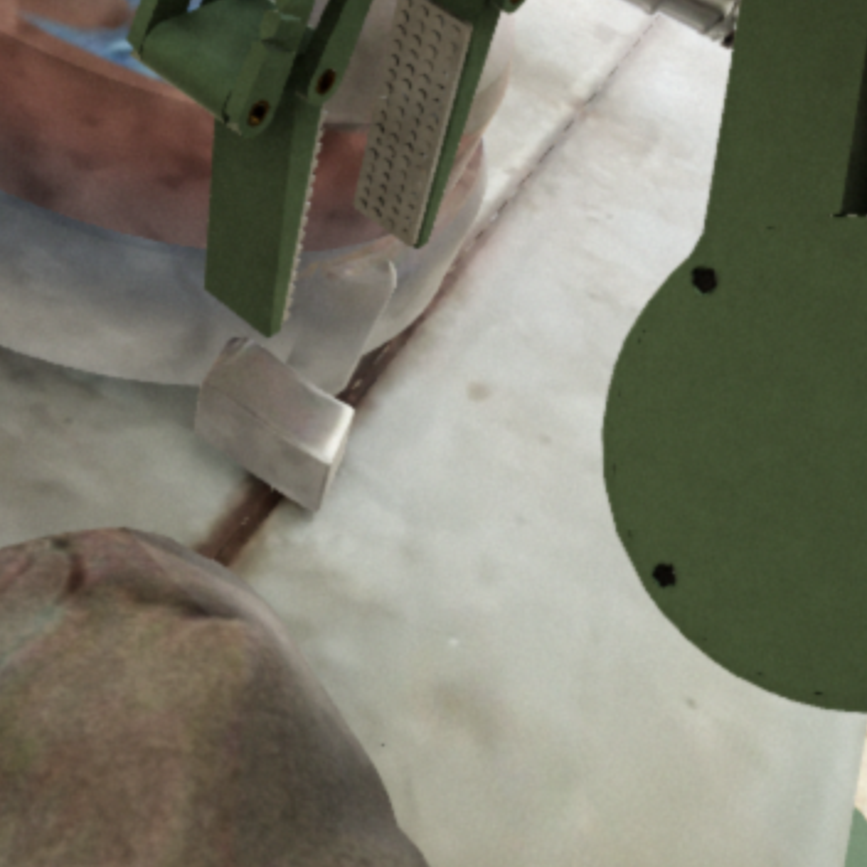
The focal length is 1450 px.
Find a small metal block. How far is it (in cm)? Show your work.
Pixel: (279, 427)
Edge pixels: (206, 374), (337, 465)
Size in the image = √((337 - 206)² + (465 - 374)²) = 160 px
Actual size ≈ 4.6 cm
Distance = focal length · actual size / size in the image = 1450 · 4.6 / 160 = 41.7 cm
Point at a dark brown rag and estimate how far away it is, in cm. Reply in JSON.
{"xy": [183, 806], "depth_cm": 31.2}
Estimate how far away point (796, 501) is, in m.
0.195
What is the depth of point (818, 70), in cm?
18.5
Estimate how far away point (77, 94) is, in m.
0.373
